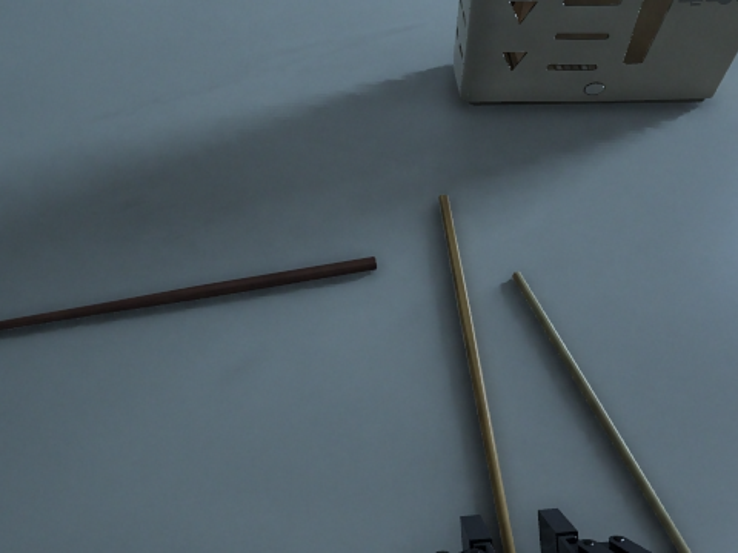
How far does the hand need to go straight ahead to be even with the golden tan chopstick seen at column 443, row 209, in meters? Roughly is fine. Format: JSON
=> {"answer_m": 0.12}
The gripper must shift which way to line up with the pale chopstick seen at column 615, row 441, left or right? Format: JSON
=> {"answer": "right"}
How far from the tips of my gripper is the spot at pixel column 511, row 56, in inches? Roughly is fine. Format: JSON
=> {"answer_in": 15}
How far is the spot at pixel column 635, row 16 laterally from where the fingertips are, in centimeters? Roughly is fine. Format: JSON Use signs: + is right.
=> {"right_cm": 12}
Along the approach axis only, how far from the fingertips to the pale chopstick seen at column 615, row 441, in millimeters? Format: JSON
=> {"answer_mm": 37}
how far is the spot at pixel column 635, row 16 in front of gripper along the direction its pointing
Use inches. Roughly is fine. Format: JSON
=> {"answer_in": 5}
